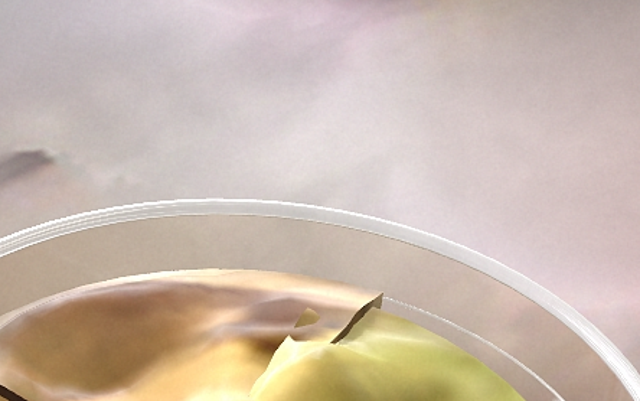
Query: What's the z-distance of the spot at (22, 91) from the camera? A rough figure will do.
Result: ~26 inches
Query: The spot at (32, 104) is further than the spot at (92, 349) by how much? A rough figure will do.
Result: ~8 inches
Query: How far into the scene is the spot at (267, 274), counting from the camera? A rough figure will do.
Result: ~19 inches
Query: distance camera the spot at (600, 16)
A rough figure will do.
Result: ~29 inches
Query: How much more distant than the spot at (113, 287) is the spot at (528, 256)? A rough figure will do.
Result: ~6 inches
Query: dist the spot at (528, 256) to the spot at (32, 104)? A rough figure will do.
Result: ~6 inches
